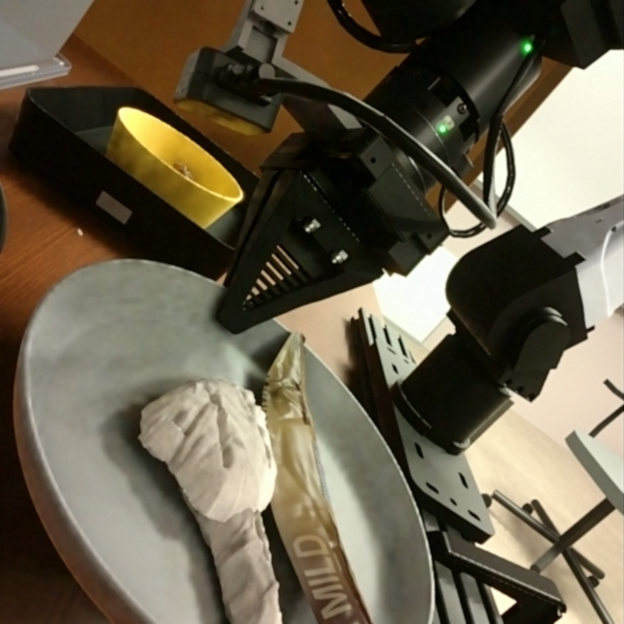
viewer distance to the crumpled white tissue at pixel (232, 467) = 20.4 cm
nearest pick (the spot at pixel (74, 314), the spot at pixel (184, 117)) = the spot at pixel (74, 314)
more remote of the spot at pixel (312, 364) and the spot at pixel (41, 357) = the spot at pixel (312, 364)
sensor-to-spot at pixel (521, 279) distance = 38.0 cm
the spot at pixel (483, 567) depth (from camera) = 32.5 cm
